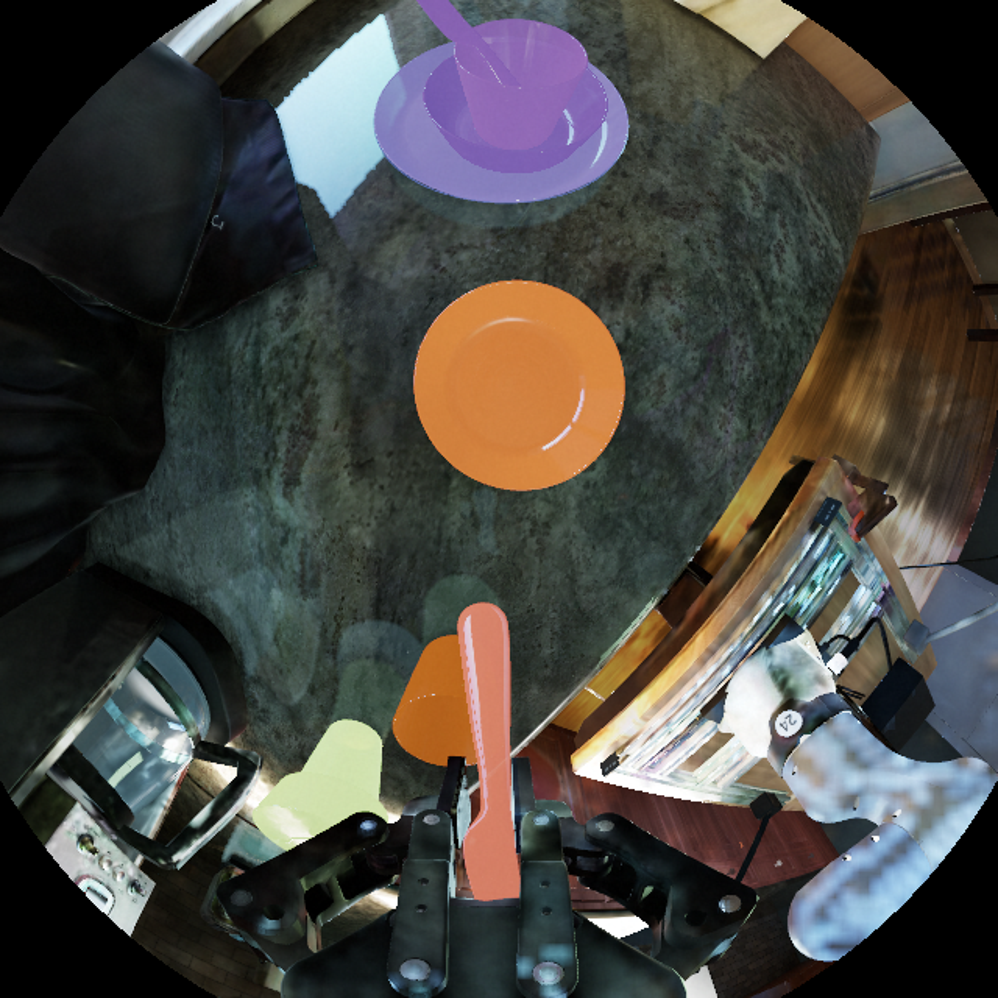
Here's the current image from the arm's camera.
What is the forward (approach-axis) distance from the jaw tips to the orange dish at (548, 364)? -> Around 4.1 inches to go.
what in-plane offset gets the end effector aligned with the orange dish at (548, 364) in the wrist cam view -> Move 1.4 inches right and 8.2 inches up.
